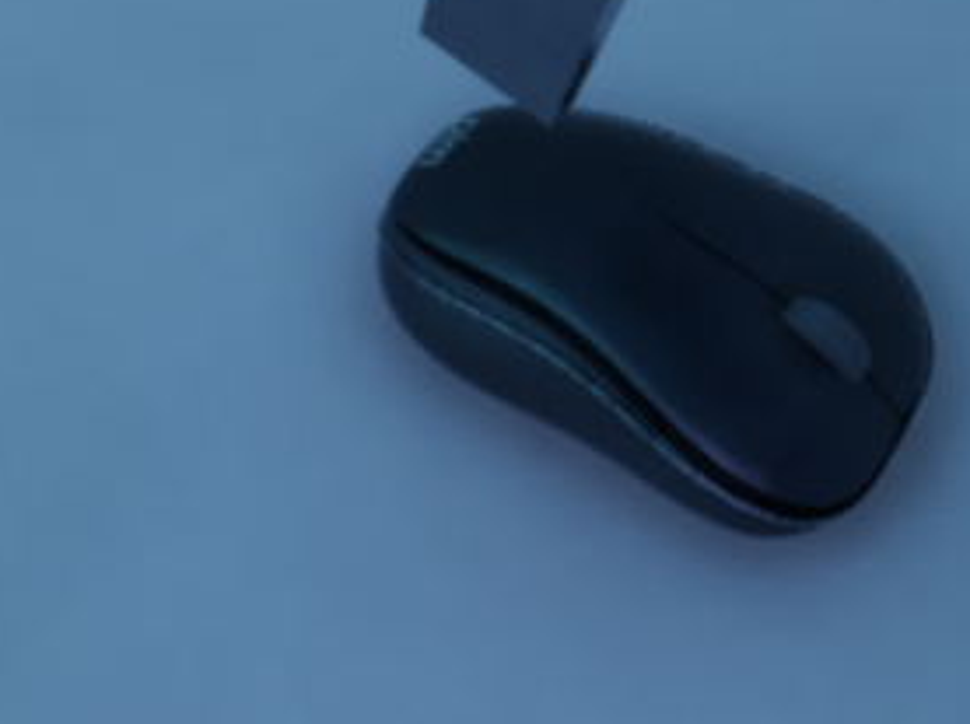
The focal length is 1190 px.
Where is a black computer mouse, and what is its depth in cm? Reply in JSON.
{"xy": [509, 250], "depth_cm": 18.6}
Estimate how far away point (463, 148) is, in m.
0.199
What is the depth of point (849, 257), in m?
0.194
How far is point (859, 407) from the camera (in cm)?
18.5
